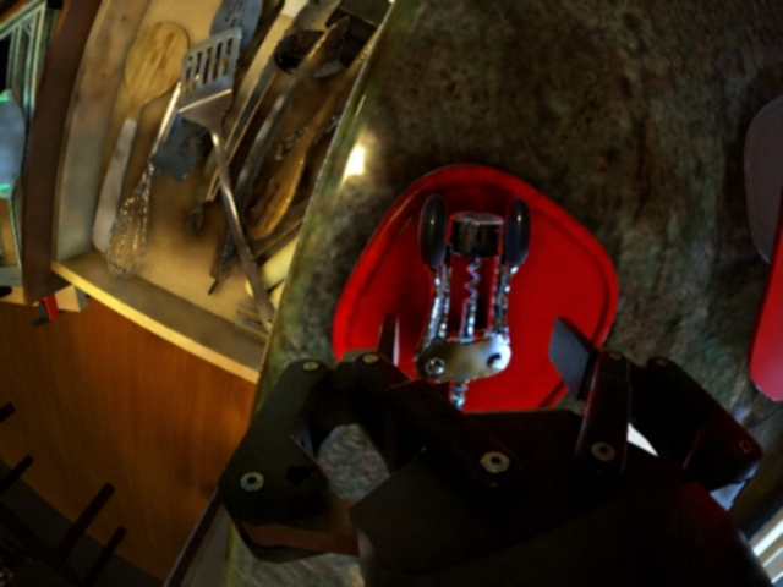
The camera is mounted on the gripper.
How far is the metal whisk located at (143,180) in front of your fingers, counting only the gripper's forward direction? Give it in metres. Number only. 0.207
Robot self-check: advance 0.074 metres in gripper direction; still short of the flat kitchen utensil located at (178,170)? Yes
would 0.07 metres of forward travel leave the gripper short of the metal slotted spatula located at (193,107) Yes
Which way in the onboard image, up or down, gets the tool pointing at the flat kitchen utensil located at (178,170)? up
In the tool frame, where vertically is the metal whisk located at (143,180) compared with the gripper's line of pointing? Give it in metres. 0.077 up
Please report the up or down distance, in the wrist camera image, between the gripper's pointing line and the metal slotted spatula. Give it in metres. 0.144 up
Measure the gap from the fingertips to the slotted utensil located at (256,70). Give it in metres. Number only. 0.312
Which one is less far from the gripper tips: pixel (137,287) or pixel (337,438)? pixel (337,438)
